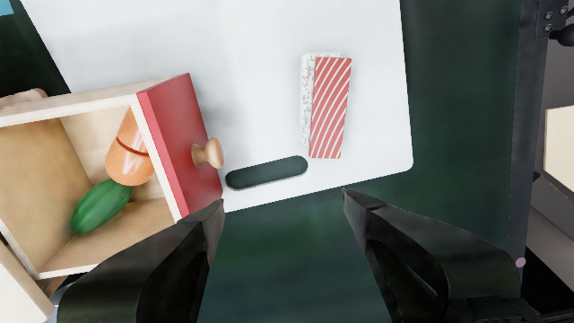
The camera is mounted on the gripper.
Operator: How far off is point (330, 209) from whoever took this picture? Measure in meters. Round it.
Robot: It's about 0.30 meters away.
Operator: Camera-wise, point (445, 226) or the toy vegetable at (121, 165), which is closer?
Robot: Point (445, 226), by the look of it.
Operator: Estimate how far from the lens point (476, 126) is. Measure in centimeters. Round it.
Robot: Roughly 27 centimeters.
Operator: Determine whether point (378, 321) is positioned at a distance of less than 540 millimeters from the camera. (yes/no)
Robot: Yes
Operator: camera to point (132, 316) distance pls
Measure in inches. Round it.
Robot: Roughly 3 inches from the viewpoint.
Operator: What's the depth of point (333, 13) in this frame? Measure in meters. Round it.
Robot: 0.22 meters or so.
